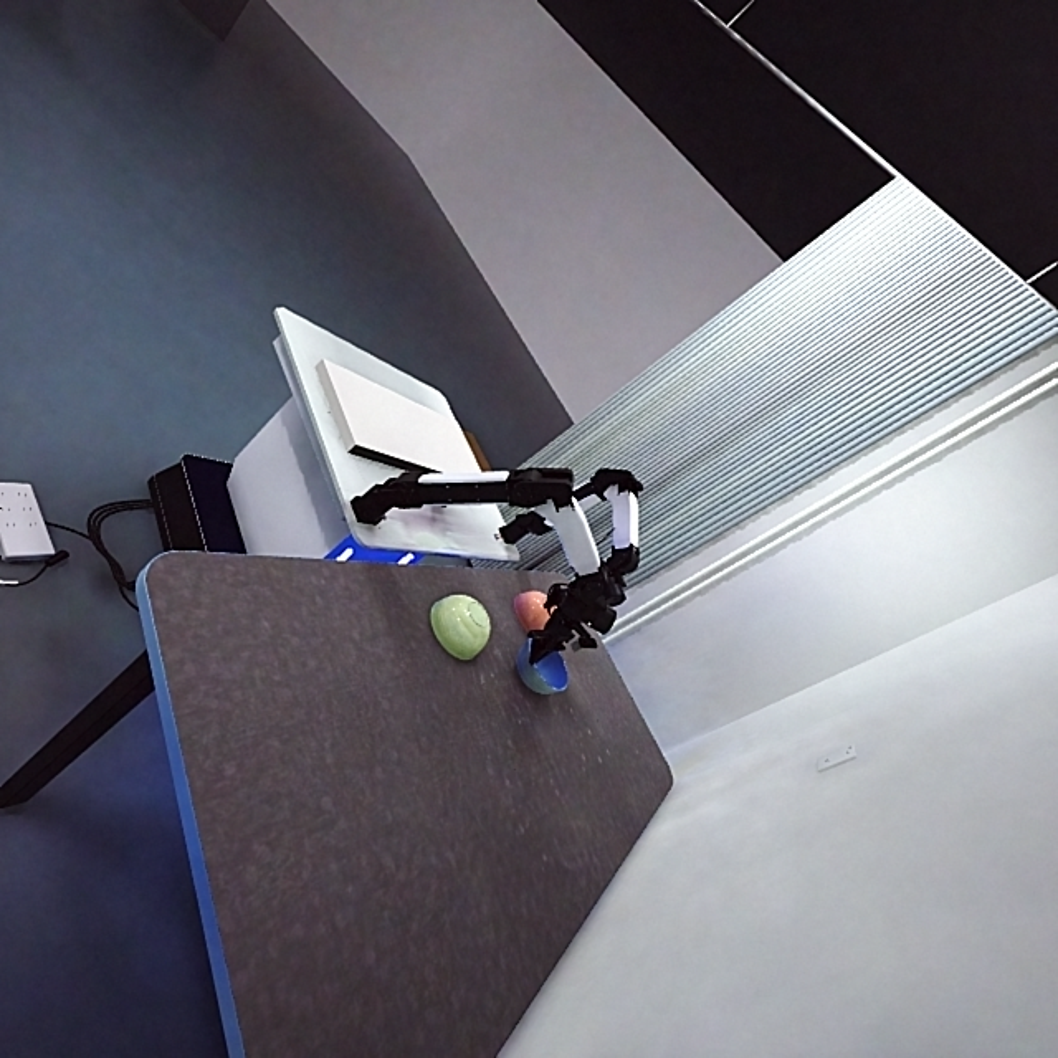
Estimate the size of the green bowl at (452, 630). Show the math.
Physical size ~ 13.9 cm
Opposite edges: (437, 601), (482, 647)
Size in the image = sqrt((482 - 437)**2 + (647 - 601)**2) = 64 px
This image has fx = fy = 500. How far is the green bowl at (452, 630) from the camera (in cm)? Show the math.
Depth = focal length * physical size / size in the image = 500 * 13.9 / 64 = 108.6 cm
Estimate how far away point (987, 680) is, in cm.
108.2
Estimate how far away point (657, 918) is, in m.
0.811
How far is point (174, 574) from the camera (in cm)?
68.6
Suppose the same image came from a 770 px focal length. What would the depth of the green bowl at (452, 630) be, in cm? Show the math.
Depth = focal length * physical size / size in the image = 770 * 13.9 / 64 = 167.2 cm
